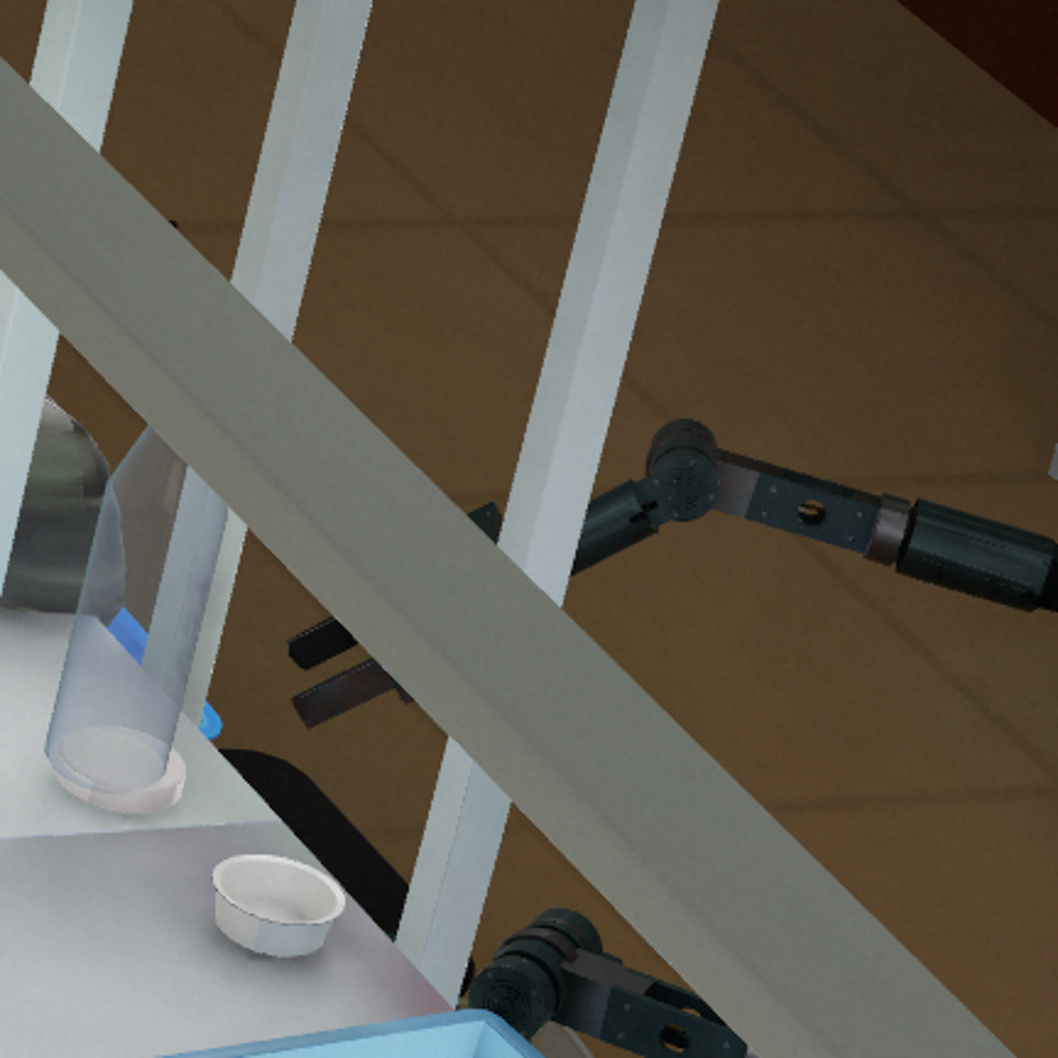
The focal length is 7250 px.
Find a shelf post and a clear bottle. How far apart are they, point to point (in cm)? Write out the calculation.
Shelf post: at (557, 527), depth ≈ 367.5 cm
Clear bottle: at (148, 647), depth ≈ 380.5 cm
Offset across the image ≈ 21.6 cm
Depth offset = 380.5 - 367.5 = 13.0 cm
Total distance = √(offset across the image² + depth offset²) = √(21.6² + 13.0²) = 25.2 cm
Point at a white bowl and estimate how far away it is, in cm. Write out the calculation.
Pixel: (297, 909)
Edges: (215, 906), (342, 906)
Size in pixels = 342 - 215 = 127 px
Physical size ≈ 6.6 cm
Depth = focal length × physical size / size in pixels = 7250 × 6.6 / 127 = 376.8 cm
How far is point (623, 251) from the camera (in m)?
3.607
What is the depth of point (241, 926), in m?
3.740
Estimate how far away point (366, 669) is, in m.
4.841
